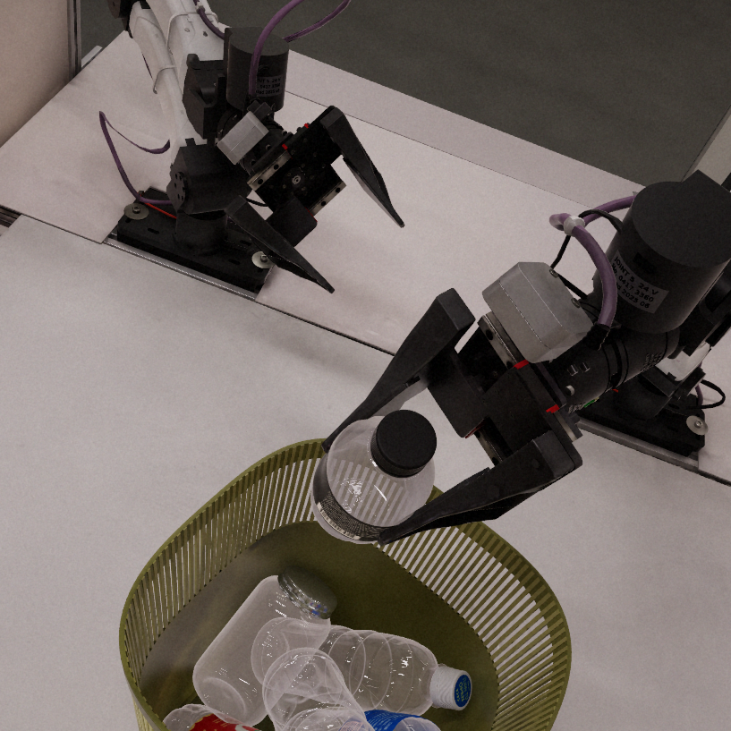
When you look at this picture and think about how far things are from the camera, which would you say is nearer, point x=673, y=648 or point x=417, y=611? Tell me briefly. That would be point x=417, y=611.
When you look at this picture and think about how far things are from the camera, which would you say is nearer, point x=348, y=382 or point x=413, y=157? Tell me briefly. That would be point x=348, y=382.
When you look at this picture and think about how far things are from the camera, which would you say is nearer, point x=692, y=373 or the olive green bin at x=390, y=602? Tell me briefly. That would be the olive green bin at x=390, y=602.
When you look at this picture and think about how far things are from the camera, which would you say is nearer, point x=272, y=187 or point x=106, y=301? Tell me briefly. That would be point x=272, y=187.
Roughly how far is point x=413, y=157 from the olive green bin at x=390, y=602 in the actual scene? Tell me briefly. ~848 millimetres
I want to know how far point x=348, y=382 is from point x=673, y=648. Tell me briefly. Approximately 478 millimetres.
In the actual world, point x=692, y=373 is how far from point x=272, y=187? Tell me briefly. Best guess: 531 millimetres.
